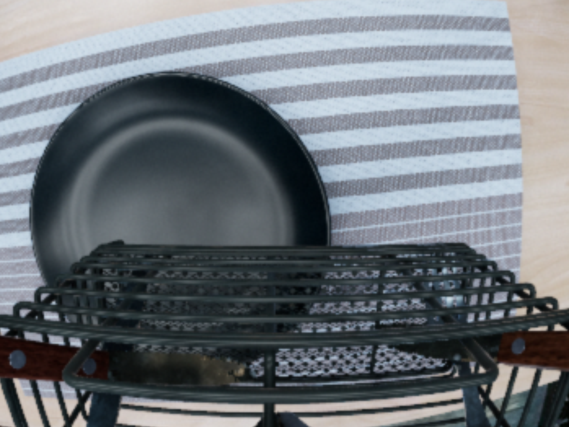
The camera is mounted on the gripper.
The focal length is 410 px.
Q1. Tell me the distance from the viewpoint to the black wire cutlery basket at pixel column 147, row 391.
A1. 8.6 cm, roughly.

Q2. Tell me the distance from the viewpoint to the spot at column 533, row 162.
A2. 28.2 cm, roughly.

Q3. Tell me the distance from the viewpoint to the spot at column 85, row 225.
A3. 27.2 cm, roughly.

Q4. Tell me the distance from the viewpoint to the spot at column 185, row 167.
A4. 26.6 cm, roughly.

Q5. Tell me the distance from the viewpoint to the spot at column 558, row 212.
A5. 29.1 cm, roughly.

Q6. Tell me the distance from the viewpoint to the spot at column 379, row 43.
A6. 26.2 cm, roughly.

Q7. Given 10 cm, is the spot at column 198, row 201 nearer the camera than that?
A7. no

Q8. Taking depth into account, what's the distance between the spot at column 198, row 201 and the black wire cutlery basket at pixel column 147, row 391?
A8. That's roughly 19.3 cm.

